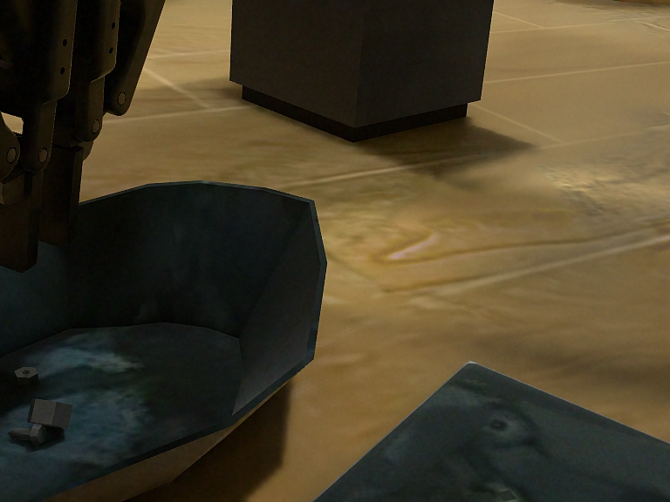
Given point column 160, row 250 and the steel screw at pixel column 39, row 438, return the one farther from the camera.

point column 160, row 250

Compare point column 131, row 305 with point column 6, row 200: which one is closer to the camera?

point column 6, row 200

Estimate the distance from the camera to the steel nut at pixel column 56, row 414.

36.9 cm

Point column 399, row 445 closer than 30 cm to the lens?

no

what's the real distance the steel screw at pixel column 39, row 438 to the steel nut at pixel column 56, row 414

1.0 cm

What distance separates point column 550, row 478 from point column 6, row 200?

20.2 cm

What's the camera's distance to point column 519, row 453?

37.4 cm

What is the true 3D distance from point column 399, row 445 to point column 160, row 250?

14.6 cm

